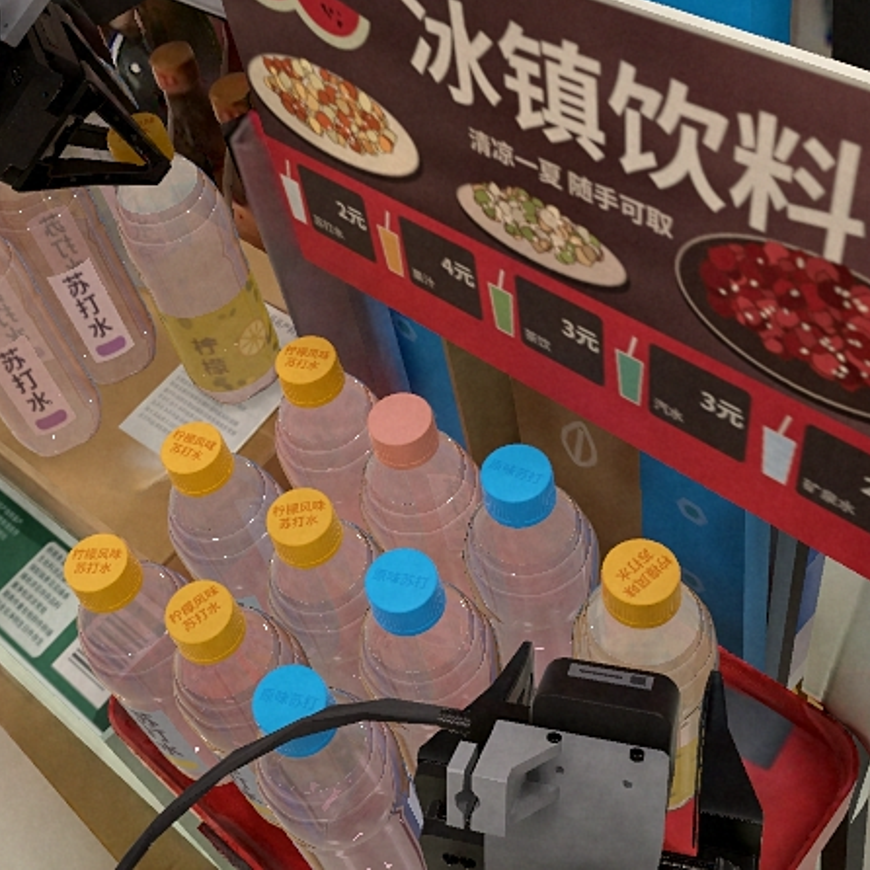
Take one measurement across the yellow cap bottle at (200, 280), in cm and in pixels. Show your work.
Real size: about 5.9 cm
Opposite edges: (154, 304), (247, 258)
Size in the image = sqrt((247 - 154)^2 + (304 - 258)^2) = 104 px
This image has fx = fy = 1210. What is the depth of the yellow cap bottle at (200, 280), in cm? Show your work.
Depth = focal length * real size / size in the image = 1210 * 5.9 / 104 = 68.6 cm
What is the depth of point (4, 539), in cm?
84.5
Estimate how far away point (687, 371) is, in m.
0.440
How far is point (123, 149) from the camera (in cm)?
61.2
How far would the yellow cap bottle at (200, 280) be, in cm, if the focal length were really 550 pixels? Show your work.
Depth = focal length * real size / size in the image = 550 * 5.9 / 104 = 31.2 cm
